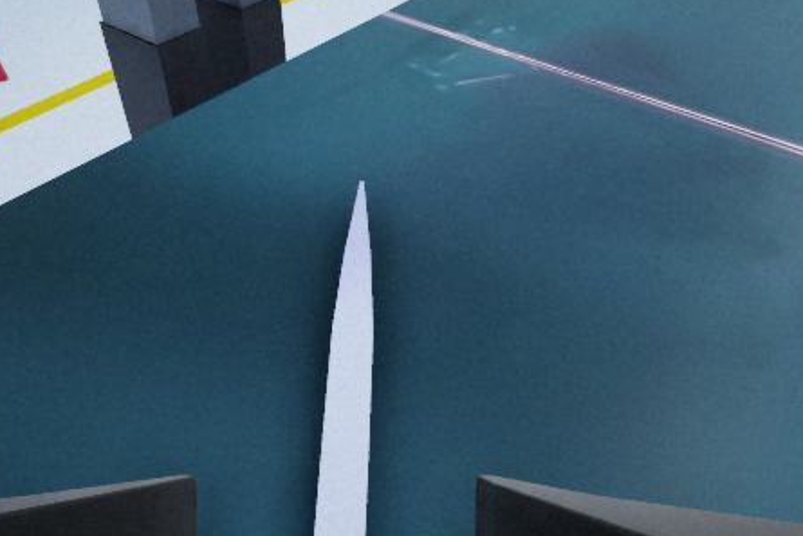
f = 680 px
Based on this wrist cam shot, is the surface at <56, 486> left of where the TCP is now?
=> yes
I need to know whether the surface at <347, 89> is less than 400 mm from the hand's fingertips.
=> yes
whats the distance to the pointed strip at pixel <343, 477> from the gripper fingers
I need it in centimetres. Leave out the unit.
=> 2.2
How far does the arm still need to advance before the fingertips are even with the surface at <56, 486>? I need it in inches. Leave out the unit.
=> 1.0
